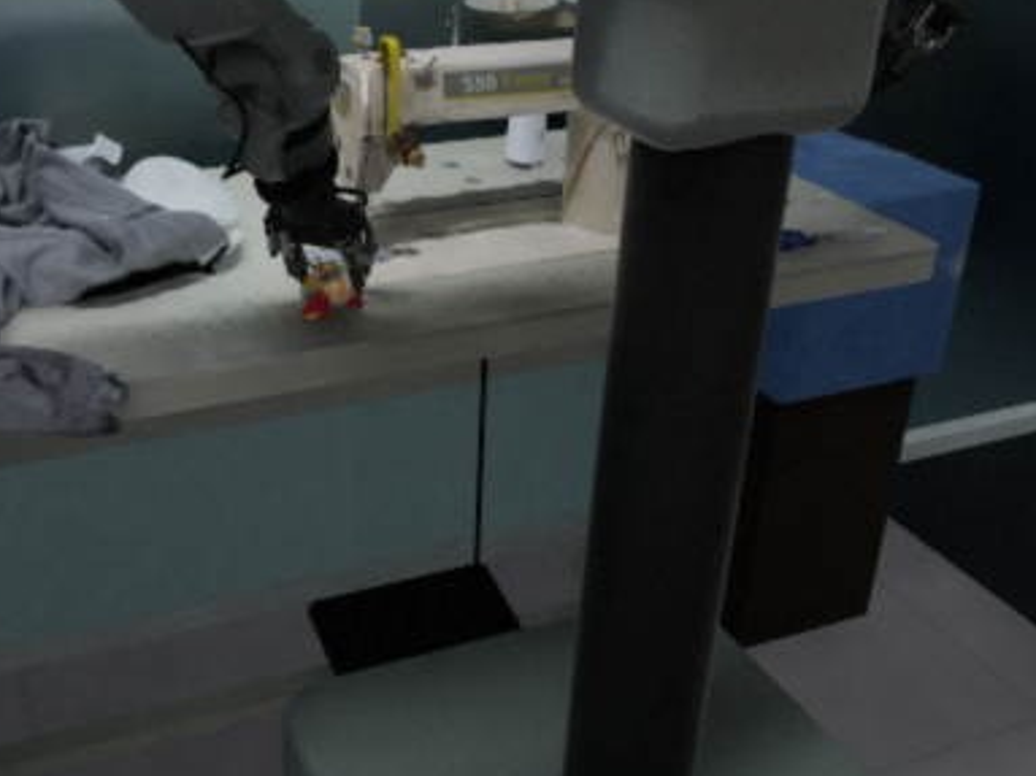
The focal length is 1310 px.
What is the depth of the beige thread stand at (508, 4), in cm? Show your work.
True size ≈ 12.1 cm
Opposite edges: (465, 4), (556, 4)
Apparent size = 556 - 465 = 91 px
Distance = focal length · true size / apparent size = 1310 · 12.1 / 91 = 174.2 cm
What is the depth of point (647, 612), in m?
1.172
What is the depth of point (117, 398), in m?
1.086
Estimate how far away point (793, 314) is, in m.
1.747
